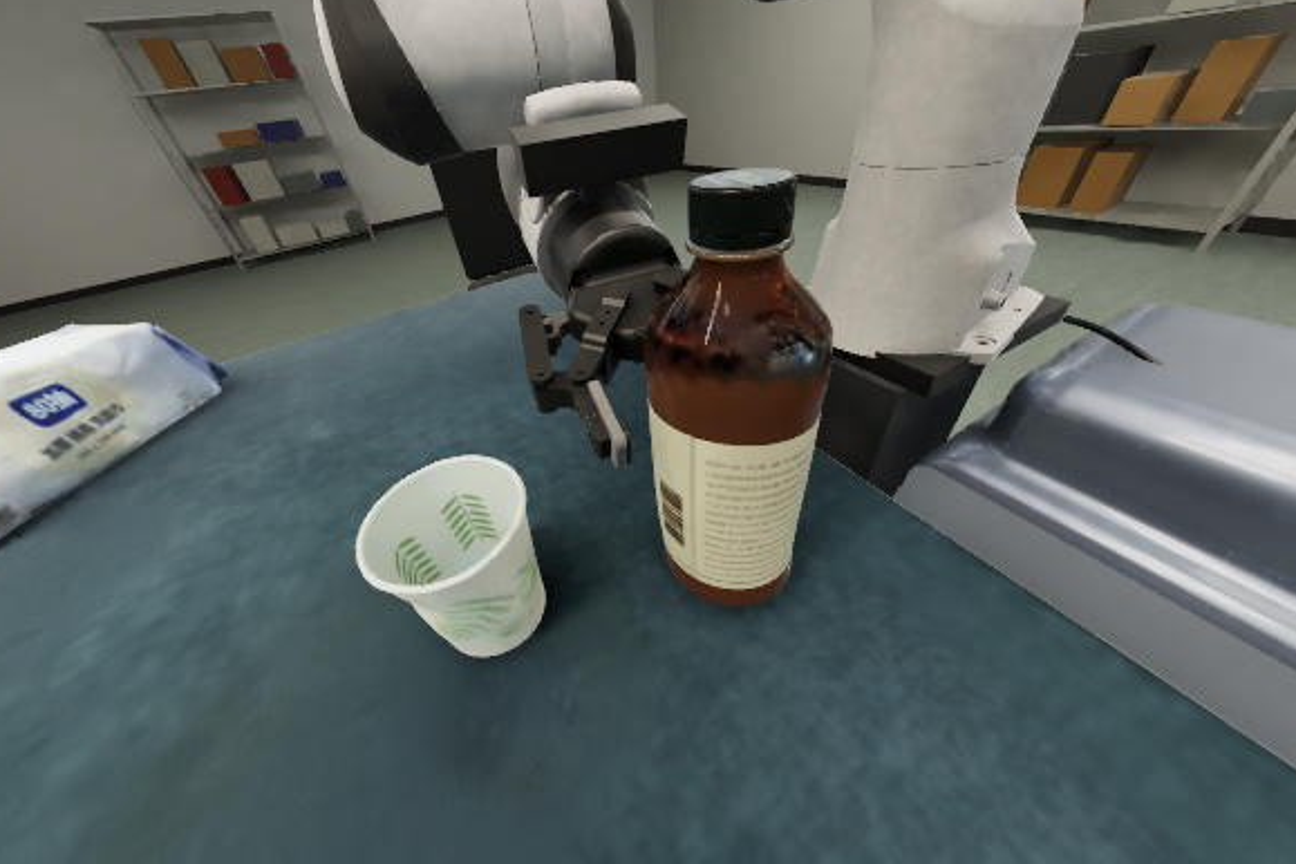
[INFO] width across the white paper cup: 3.8 in
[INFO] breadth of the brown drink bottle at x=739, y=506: 2.4 in
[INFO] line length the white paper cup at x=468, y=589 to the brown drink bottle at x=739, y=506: 4.4 in
